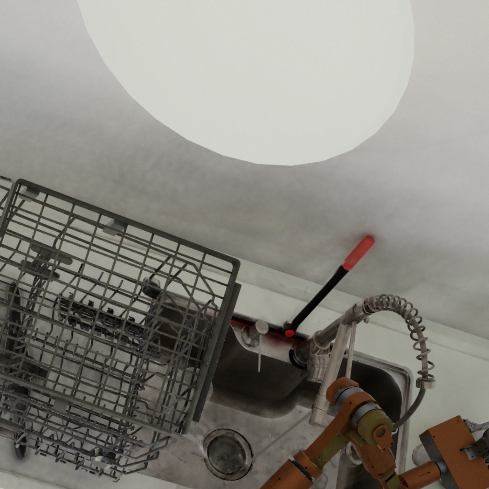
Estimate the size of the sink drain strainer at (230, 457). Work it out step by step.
True span ≈ 11.6 cm
Edge pixels: (208, 435), (247, 474)
Apparent span = √((247 - 208)² + (474 - 435)²) = 55 px
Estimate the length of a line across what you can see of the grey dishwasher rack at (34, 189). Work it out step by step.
True span ≈ 35.9 cm
Edge pixels: (72, 402), (133, 220)
Apparent span = √((133 - 72)² + (402 - 220)²) = 192 px
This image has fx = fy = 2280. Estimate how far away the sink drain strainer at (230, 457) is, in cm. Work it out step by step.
Depth = focal length × true span / apparent span = 2280 × 11.6 / 55 = 480.9 cm
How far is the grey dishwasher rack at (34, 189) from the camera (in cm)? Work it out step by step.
Depth = focal length × true span / apparent span = 2280 × 35.9 / 192 = 426.3 cm
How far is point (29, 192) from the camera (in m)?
4.11
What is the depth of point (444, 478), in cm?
451.0
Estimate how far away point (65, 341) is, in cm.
409.4
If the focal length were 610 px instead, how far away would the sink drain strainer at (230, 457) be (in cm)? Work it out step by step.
Depth = focal length × true span / apparent span = 610 × 11.6 / 55 = 128.7 cm
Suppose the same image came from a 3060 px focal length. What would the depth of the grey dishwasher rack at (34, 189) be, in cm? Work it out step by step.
Depth = focal length × true span / apparent span = 3060 × 35.9 / 192 = 572.2 cm
